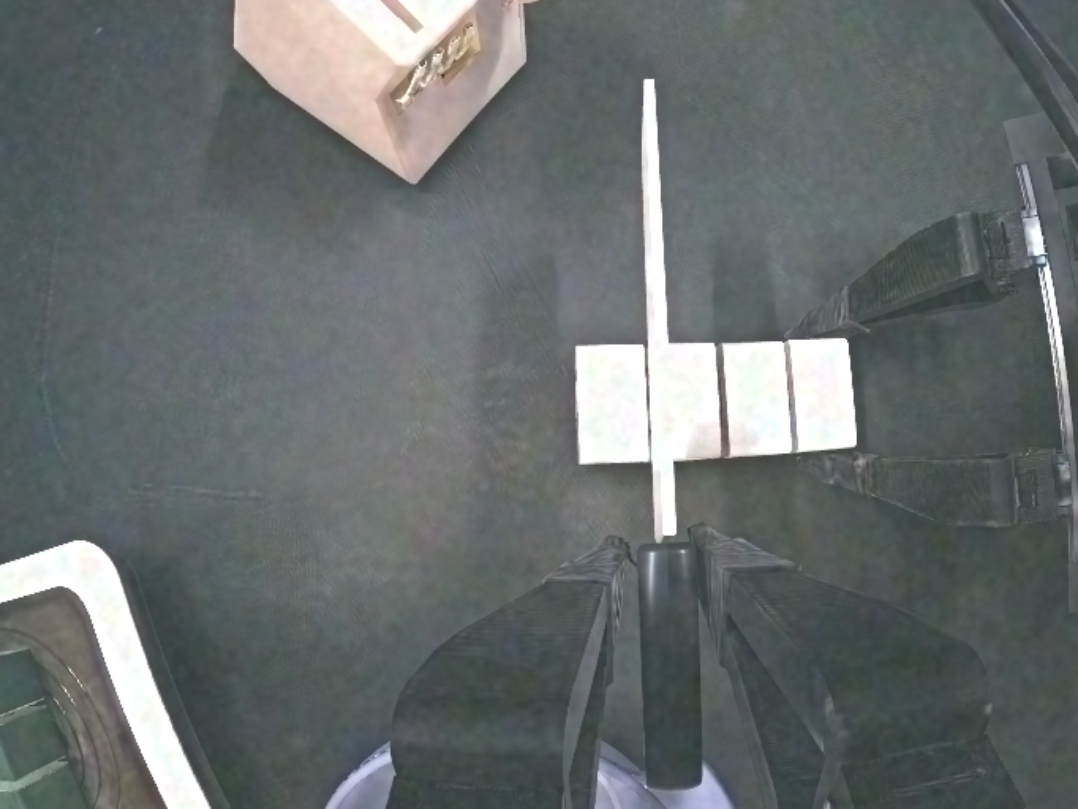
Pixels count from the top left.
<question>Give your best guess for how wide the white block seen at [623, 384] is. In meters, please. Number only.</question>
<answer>0.022</answer>
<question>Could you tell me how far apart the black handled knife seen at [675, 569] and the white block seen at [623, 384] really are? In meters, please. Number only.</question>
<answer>0.092</answer>
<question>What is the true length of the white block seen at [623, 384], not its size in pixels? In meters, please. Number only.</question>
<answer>0.037</answer>
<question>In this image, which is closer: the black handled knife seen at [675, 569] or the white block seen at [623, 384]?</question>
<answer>black handled knife</answer>
